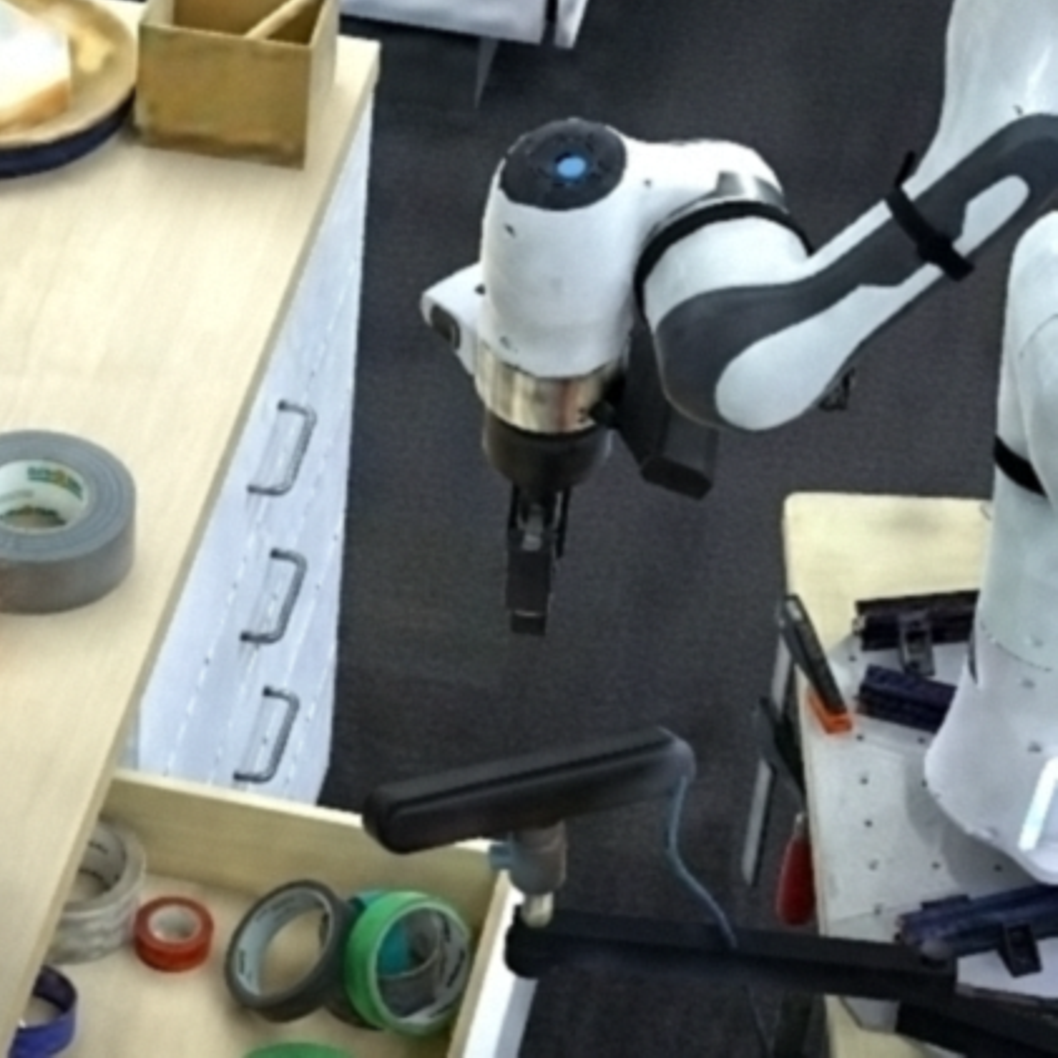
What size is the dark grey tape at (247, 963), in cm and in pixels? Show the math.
Actual span ≈ 9.6 cm
Edge pixels: (241, 1003), (345, 899)
Span in the image = √((345 − 241)² + (1003 − 899)²) = 147 px
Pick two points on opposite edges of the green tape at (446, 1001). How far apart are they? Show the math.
Actual span ≈ 9.0 cm
Edge pixels: (391, 1029), (425, 894)
Span in the image = √((425 − 391)² + (1029 − 894)²) = 139 px
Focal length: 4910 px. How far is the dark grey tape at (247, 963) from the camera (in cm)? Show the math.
Distance = focal length × actual span ÷ span in the image = 4910 × 9.6 ÷ 147 = 320.7 cm
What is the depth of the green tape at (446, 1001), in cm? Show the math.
Distance = focal length × actual span ÷ span in the image = 4910 × 9.0 ÷ 139 = 317.9 cm
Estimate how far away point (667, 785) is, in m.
2.511
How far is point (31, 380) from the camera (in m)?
3.505
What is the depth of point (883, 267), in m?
2.668
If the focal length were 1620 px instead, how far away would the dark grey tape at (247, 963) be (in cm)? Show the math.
Distance = focal length × actual span ÷ span in the image = 1620 × 9.6 ÷ 147 = 105.8 cm
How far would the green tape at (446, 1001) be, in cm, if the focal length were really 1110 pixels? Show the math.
Distance = focal length × actual span ÷ span in the image = 1110 × 9.0 ÷ 139 = 71.9 cm
